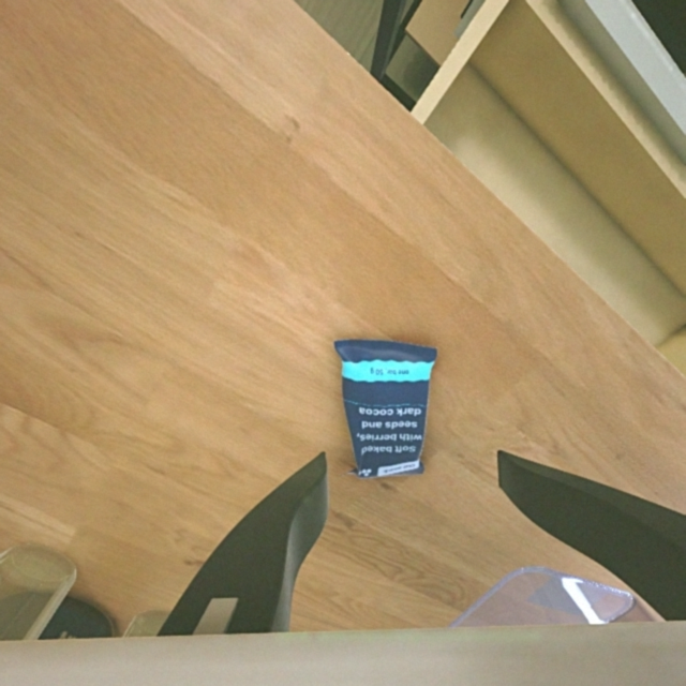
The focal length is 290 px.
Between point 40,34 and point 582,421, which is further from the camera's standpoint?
point 582,421

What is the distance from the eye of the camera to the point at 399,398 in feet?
0.621

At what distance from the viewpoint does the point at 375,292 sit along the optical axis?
0.580 feet

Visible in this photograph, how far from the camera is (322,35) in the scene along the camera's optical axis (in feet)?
0.426

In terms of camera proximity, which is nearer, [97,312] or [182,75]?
[182,75]

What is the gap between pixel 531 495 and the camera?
0.376 feet

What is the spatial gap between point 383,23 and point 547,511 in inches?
30.35

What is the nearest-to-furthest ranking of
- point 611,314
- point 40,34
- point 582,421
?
point 40,34 → point 611,314 → point 582,421

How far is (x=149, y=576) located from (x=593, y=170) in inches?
23.52

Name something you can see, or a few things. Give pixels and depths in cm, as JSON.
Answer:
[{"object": "protein bar", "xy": [375, 426], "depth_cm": 19.8}]

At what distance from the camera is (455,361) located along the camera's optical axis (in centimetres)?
19.6

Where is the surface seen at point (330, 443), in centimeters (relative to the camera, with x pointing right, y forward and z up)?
(-0.9, 22.5, -7.7)

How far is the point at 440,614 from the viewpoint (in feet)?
1.068

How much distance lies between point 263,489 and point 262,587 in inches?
8.06

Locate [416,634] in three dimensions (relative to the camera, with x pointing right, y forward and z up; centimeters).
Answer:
(1.1, 4.2, -4.2)

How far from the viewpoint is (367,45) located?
2.705ft

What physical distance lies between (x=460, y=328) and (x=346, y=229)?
0.093m

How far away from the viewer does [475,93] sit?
287 mm
